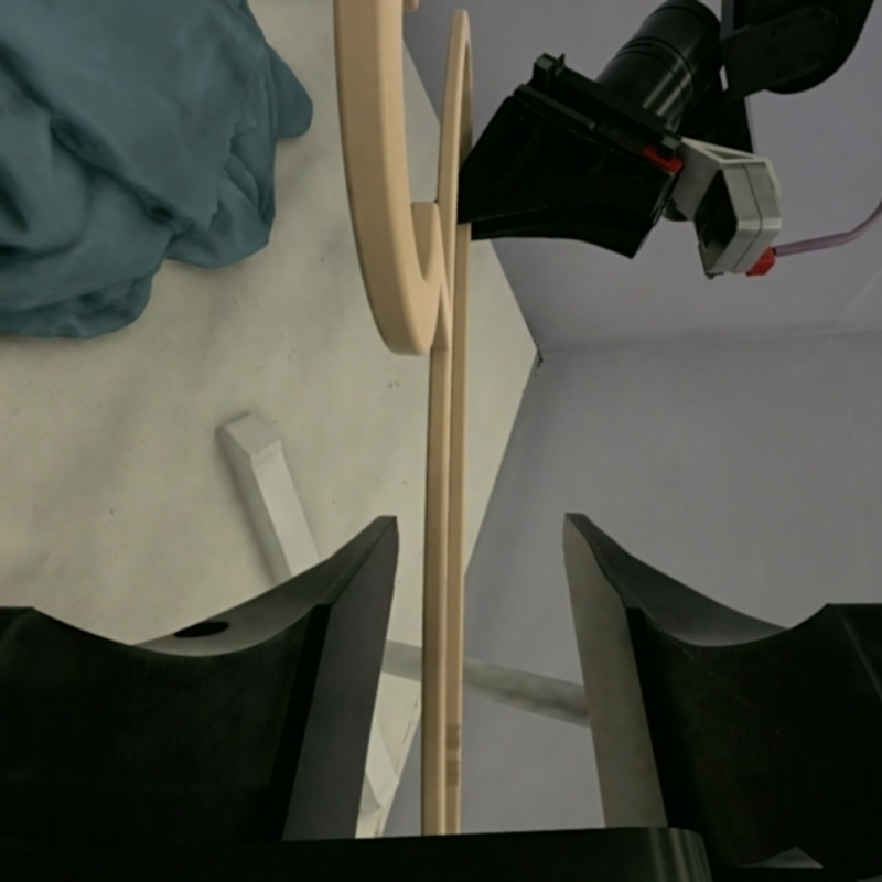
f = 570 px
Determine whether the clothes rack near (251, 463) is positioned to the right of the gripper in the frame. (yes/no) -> No.
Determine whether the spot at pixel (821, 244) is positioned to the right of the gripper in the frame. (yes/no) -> Yes.
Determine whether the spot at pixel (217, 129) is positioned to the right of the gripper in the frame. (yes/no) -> No.
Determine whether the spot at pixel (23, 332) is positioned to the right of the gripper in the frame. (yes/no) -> No.
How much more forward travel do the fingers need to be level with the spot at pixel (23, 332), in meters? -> Looks like 0.150 m.
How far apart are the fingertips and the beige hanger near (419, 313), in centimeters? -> Looks like 6.0 cm.
